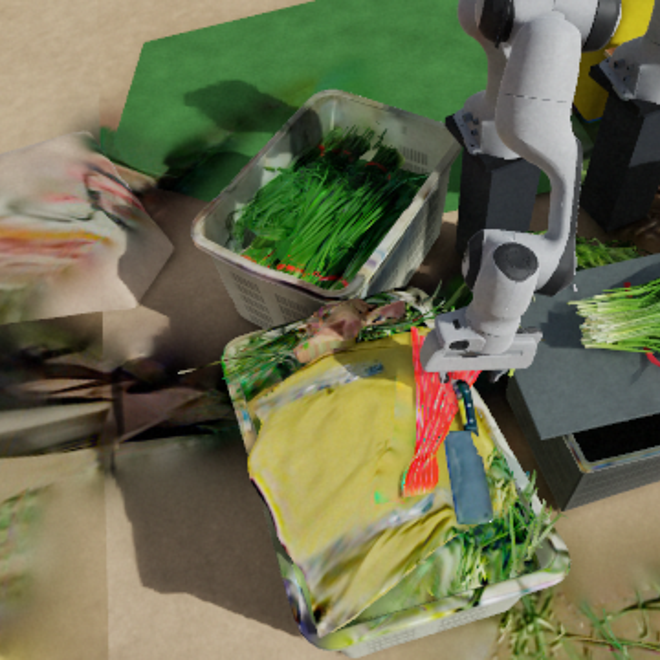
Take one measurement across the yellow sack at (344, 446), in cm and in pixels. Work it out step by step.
Real size ≈ 44.6 cm
Edge pixels: (315, 358), (392, 588)
Size in pixels = √((392 - 315)² + (588 - 358)²) = 243 px
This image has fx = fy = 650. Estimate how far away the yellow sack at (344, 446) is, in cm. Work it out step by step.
Depth = focal length × real size / size in pixels = 650 × 44.6 / 243 = 119.3 cm
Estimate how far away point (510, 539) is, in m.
1.10
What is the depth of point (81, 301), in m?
1.95
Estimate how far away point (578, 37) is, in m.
0.94
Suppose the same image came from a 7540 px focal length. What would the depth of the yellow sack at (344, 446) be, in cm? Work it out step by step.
Depth = focal length × real size / size in pixels = 7540 × 44.6 / 243 = 1383.9 cm
